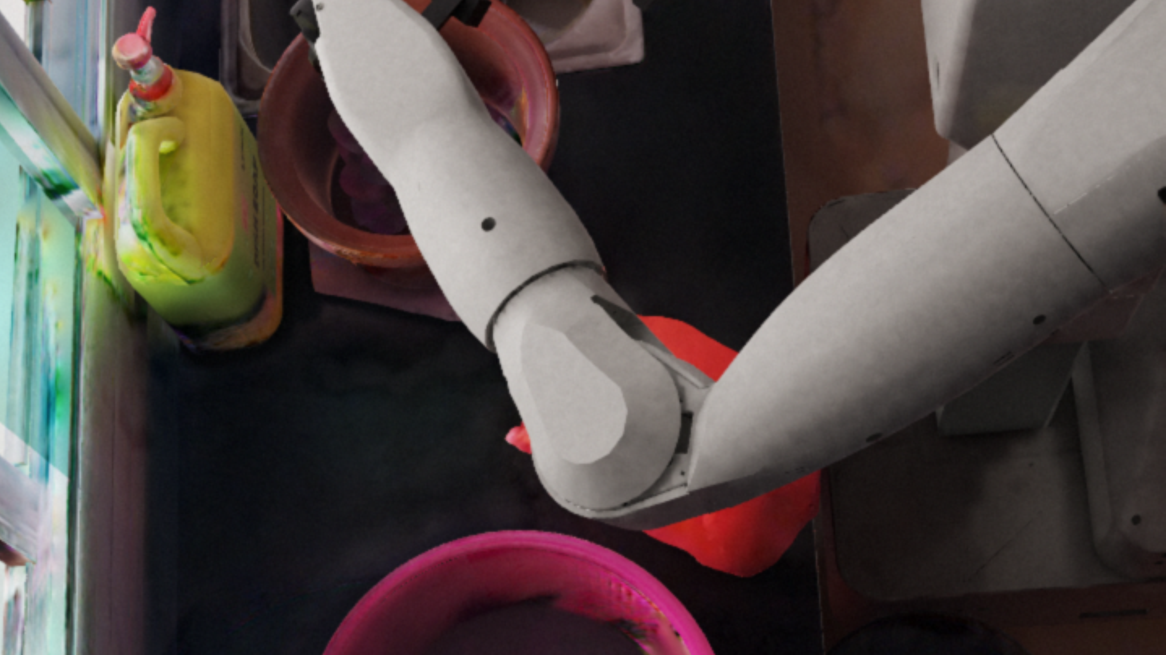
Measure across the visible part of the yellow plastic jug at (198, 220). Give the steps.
True span: about 26.0 cm
Edges: (196, 72), (201, 355)
Apparent span = sqrt((201 - 196)^2 + (355 - 72)^2) = 283 px
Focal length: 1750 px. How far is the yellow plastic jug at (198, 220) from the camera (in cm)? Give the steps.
Distance = focal length * true span / apparent span = 1750 * 26.0 / 283 = 160.8 cm
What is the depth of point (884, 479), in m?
2.003
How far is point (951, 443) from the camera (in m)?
1.998
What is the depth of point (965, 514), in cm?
197.1
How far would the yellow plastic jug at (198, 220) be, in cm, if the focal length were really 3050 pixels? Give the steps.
Distance = focal length * true span / apparent span = 3050 * 26.0 / 283 = 280.2 cm
